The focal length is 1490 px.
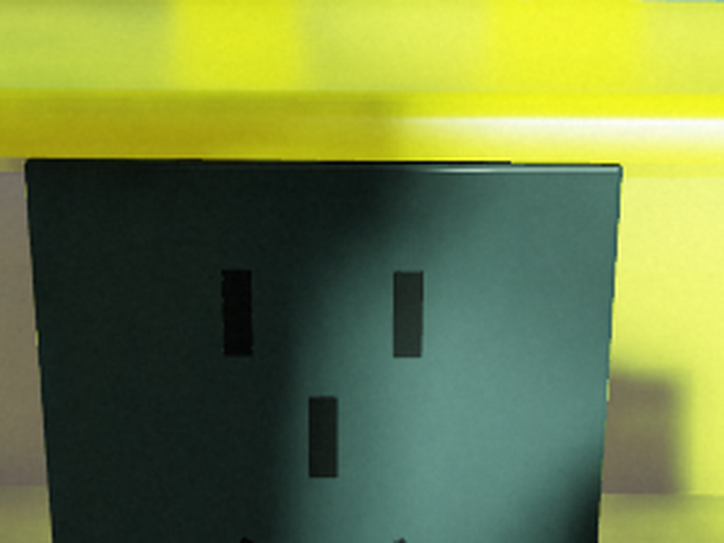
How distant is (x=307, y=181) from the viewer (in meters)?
0.107

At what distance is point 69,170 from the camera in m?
0.107

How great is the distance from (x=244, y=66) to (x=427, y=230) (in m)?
0.019

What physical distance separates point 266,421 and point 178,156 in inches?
0.86

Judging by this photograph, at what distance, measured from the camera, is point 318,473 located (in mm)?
114

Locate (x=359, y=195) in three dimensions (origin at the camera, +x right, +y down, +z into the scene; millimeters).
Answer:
(0, -5, 108)

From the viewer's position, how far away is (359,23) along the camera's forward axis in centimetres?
13.4

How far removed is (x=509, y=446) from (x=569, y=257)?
0.051ft

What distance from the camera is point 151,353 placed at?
4.39 inches

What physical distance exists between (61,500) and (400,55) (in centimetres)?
4.4

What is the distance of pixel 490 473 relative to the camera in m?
0.114

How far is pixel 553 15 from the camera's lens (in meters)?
0.139

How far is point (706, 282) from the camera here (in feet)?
0.514

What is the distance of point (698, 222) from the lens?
0.155m

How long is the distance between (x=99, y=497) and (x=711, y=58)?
0.059 metres

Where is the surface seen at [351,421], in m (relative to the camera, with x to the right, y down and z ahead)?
(-0.001, 0.011, 0.113)

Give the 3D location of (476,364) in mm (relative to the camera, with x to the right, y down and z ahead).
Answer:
(9, 7, 111)

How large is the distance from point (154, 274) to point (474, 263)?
0.023 meters
